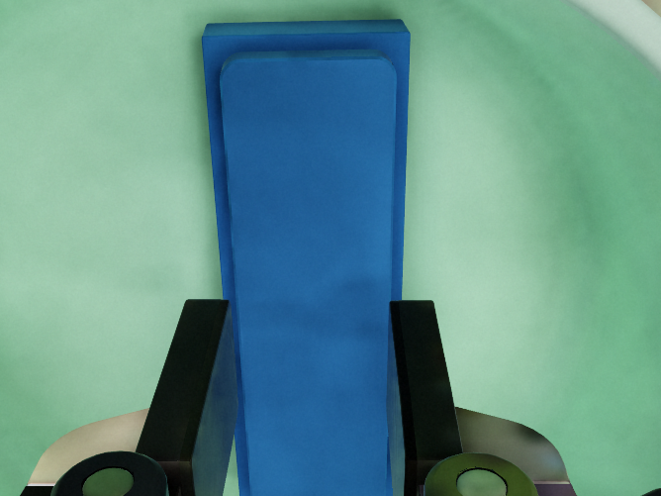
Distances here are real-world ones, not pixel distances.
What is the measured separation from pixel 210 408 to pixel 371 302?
0.146 feet

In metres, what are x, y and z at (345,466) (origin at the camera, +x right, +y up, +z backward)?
(0.003, -0.042, -0.160)

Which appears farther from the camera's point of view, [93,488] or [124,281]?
[124,281]

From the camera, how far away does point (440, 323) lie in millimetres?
164

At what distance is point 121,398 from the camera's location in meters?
0.166

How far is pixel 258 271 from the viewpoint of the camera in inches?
5.51

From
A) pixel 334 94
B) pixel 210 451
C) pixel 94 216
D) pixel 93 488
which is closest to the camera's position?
pixel 93 488

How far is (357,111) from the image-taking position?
128 mm

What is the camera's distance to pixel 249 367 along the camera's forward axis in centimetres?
14.9

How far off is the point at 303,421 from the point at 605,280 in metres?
0.062

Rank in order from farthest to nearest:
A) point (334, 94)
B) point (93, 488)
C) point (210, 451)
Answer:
point (334, 94) → point (210, 451) → point (93, 488)

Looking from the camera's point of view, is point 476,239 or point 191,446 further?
point 476,239

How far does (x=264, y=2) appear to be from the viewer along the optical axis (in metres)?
0.134

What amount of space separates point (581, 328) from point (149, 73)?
9.3 cm

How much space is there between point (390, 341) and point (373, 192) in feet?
0.084

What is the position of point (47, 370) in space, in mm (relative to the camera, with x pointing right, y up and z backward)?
(-55, -24, -162)

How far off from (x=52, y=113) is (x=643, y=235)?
0.325 feet

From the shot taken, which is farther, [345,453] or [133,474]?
[345,453]

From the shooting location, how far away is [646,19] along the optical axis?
8.6 cm

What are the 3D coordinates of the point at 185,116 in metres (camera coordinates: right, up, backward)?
(-0.024, 0.022, -0.141)

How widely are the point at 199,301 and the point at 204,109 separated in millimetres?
35

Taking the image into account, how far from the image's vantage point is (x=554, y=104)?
0.457 ft

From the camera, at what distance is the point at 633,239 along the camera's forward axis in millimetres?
140
